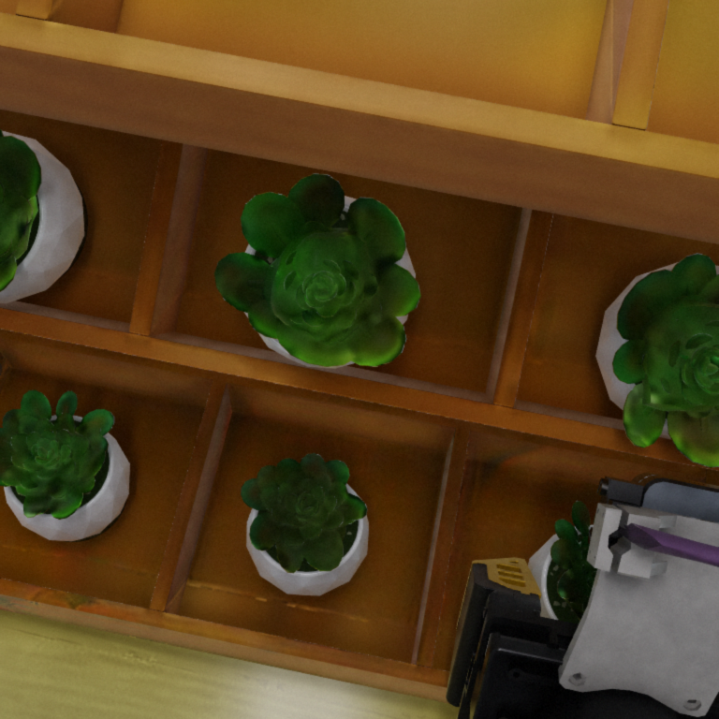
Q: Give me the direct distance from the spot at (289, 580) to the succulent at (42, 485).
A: ~4.8 inches
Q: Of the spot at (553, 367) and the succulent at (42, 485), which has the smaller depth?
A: The spot at (553, 367) is the nearer one.
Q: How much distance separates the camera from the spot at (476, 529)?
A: It's 21.3 inches away.
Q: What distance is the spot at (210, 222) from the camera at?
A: Its depth is about 15.3 inches.
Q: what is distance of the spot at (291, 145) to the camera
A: Somewhere near 9.6 inches.
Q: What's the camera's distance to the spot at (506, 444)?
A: It's 20.8 inches away.
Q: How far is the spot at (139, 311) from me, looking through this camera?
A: It's roughly 13.9 inches from the lens.
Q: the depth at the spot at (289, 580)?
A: About 19.2 inches from the camera.
